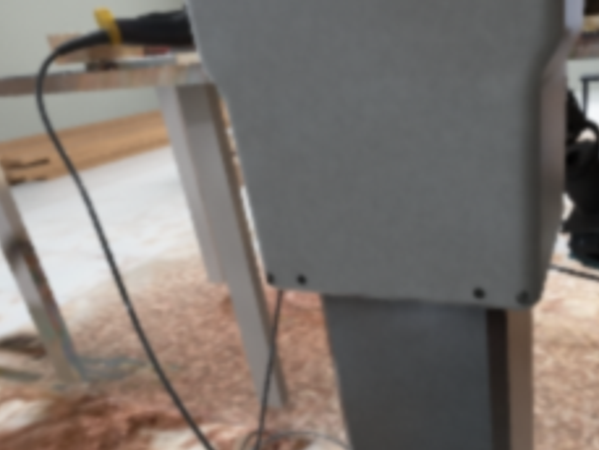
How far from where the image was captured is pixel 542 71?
205 millimetres

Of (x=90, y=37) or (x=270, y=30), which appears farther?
(x=90, y=37)

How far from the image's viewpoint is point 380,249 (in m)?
0.27

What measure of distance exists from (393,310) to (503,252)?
87 millimetres

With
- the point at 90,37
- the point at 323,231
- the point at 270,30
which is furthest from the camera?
the point at 90,37

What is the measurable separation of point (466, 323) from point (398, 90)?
134mm

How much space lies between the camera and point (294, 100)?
0.878 ft

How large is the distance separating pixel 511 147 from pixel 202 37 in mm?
163

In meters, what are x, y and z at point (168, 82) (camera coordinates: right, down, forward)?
(-0.203, -0.238, 0.975)

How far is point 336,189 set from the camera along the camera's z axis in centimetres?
27.3

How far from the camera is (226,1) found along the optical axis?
268mm

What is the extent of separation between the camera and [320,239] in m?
0.29

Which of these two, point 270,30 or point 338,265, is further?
point 338,265

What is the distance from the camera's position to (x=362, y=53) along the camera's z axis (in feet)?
0.79

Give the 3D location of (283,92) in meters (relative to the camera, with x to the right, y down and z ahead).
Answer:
(-0.004, -0.065, 0.269)

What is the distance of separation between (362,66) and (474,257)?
0.345ft

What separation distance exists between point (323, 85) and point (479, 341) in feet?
0.53

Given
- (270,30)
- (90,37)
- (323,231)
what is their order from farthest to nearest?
(90,37), (323,231), (270,30)

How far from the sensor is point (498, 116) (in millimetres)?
215

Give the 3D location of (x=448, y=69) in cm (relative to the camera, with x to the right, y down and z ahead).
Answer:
(6.6, -6.8, 22.0)

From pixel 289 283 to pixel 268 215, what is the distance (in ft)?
0.14

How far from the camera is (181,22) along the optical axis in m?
0.82
